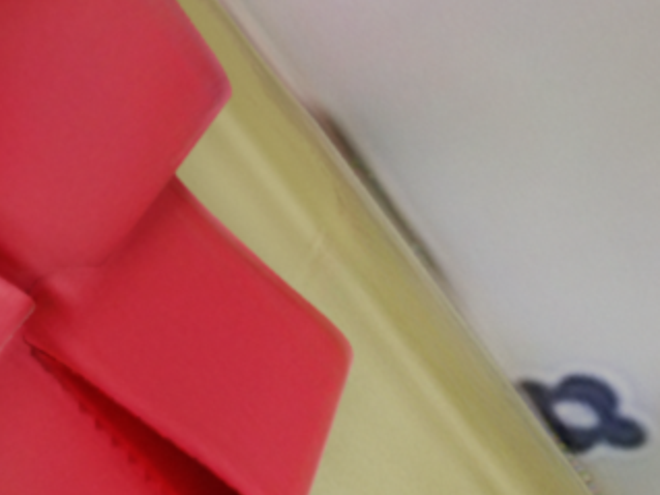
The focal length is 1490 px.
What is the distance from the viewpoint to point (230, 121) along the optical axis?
1.032ft

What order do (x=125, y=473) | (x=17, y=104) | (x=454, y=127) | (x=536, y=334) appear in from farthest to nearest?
(x=536, y=334) → (x=454, y=127) → (x=125, y=473) → (x=17, y=104)

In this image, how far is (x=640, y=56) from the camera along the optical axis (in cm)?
28.8

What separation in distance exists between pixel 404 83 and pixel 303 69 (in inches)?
0.92

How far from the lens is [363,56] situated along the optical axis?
315 millimetres

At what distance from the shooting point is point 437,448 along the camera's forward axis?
13.70 inches

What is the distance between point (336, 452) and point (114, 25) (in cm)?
11.5

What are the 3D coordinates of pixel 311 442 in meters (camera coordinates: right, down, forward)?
(-0.003, 0.036, 0.276)

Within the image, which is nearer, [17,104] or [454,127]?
[17,104]

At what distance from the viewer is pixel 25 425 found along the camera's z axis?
25.5cm

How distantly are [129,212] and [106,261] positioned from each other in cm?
1.1

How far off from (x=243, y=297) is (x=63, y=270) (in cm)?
3.6

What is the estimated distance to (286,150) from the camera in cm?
32.7

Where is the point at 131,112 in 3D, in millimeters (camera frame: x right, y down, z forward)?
(-34, -23, 256)

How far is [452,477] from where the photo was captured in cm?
35.0

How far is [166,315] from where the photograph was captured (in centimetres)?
27.0

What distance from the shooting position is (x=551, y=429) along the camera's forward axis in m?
0.386

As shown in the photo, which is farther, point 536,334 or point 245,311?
point 536,334

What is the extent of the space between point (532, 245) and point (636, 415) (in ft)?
0.194

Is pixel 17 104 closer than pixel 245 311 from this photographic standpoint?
Yes

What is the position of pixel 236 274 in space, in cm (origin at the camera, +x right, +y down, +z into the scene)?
(-1.8, 0.5, 28.4)

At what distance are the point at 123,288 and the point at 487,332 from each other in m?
0.125

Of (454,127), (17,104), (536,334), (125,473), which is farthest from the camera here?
(536,334)
